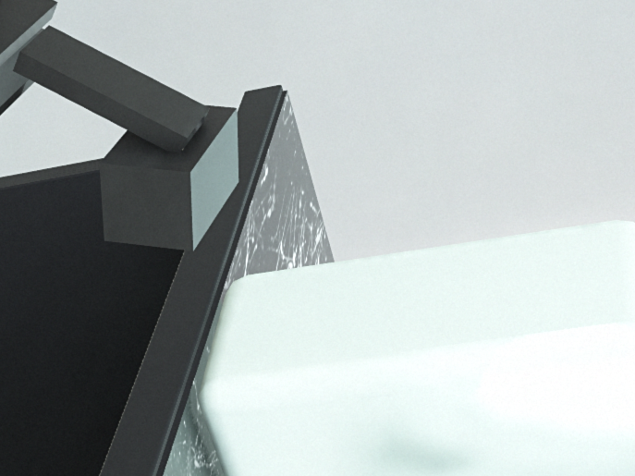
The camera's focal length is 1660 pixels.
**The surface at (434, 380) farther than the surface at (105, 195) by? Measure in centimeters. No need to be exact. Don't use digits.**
thirty-five centimetres

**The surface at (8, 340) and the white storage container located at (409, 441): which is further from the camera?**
the surface at (8, 340)

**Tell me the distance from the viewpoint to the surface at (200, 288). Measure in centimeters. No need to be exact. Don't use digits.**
eighty-eight centimetres

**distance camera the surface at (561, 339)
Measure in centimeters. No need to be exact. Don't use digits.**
seventy-six centimetres

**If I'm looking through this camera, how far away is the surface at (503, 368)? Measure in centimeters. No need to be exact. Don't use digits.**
seventy-six centimetres

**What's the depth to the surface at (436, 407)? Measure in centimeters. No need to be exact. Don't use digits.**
seventy-seven centimetres

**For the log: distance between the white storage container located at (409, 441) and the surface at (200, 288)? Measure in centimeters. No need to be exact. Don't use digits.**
sixteen centimetres

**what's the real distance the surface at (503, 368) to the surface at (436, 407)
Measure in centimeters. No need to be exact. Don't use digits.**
four centimetres

